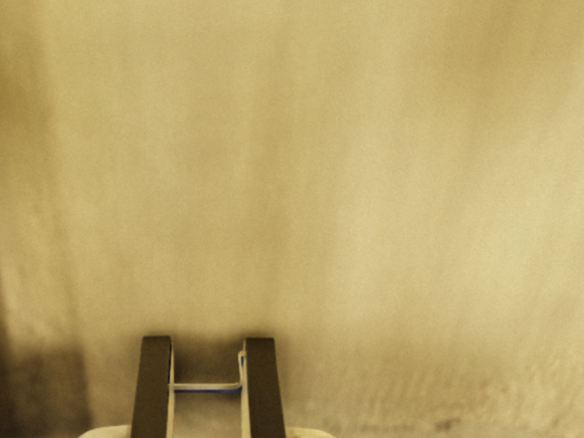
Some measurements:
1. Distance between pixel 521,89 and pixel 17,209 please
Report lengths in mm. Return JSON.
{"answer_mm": 100}
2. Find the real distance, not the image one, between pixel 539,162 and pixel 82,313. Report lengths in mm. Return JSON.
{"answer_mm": 101}
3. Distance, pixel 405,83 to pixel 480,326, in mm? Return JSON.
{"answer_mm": 62}
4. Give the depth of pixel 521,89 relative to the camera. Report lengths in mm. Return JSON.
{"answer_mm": 120}
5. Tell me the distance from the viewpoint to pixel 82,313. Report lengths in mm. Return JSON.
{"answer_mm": 133}
